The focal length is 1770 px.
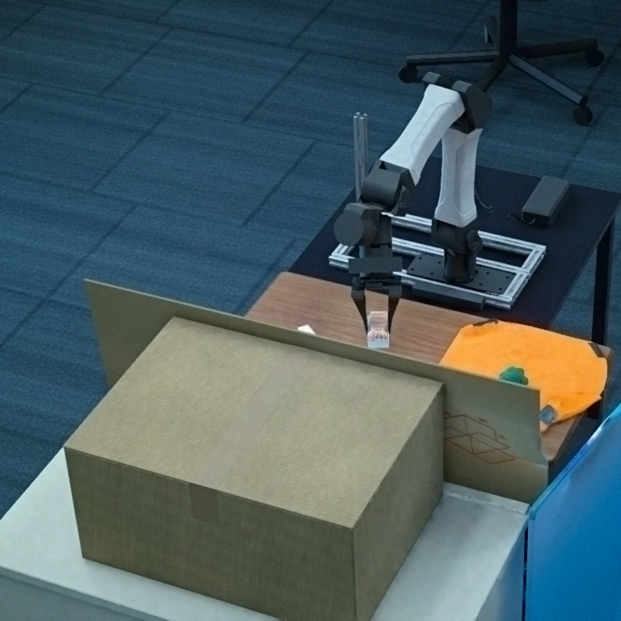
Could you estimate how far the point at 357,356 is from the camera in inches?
115.36

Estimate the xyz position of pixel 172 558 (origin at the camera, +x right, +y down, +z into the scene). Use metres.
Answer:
(-0.221, 0.397, 2.838)

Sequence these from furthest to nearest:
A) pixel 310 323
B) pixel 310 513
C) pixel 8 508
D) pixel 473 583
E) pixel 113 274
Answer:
pixel 113 274 → pixel 8 508 → pixel 310 323 → pixel 473 583 → pixel 310 513

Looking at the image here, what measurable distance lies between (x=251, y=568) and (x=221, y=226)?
7.479ft

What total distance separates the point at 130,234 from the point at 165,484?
2.26 metres

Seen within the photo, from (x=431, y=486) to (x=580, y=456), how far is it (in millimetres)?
250

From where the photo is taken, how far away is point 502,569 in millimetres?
2889

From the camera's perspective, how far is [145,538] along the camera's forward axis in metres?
2.84

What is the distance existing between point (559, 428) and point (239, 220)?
83.80 inches

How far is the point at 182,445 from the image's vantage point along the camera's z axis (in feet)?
9.14

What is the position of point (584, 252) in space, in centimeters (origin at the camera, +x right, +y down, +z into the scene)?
(53.9, -11.4, 348.9)

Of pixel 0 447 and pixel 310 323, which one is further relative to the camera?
pixel 0 447

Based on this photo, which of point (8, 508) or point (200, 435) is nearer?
point (200, 435)

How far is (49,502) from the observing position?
10.037ft

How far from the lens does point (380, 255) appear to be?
305.0 cm

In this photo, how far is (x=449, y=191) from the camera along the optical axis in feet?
10.71

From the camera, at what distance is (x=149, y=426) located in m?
2.83
